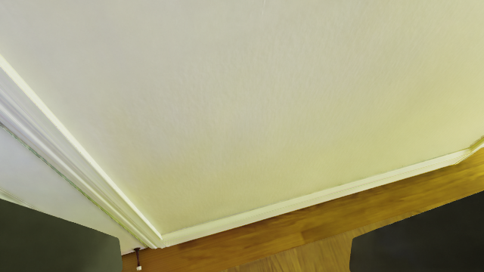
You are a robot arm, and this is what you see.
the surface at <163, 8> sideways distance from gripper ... left: 9.1 centimeters
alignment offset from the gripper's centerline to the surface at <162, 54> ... left: 10.6 centimeters / up: 4.9 centimeters
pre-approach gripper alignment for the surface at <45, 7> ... left: 20.6 centimeters / up: 10.1 centimeters
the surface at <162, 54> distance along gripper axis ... 35.4 centimeters
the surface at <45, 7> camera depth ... 32.7 centimeters
